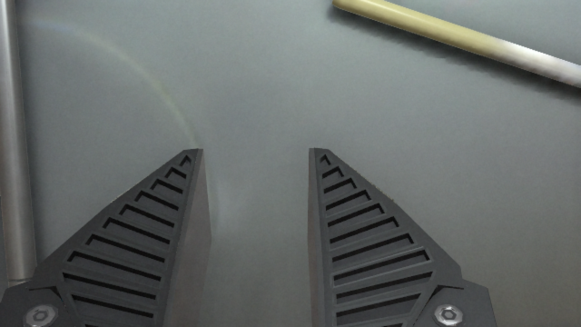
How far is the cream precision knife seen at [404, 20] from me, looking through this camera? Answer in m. ~0.184 meters
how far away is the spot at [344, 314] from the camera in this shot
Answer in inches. ~4.4 inches
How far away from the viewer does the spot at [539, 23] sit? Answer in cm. ~19.3 centimeters
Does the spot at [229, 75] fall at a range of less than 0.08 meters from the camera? no
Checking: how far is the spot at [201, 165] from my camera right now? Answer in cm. ~14.5 centimeters
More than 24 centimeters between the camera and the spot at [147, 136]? no
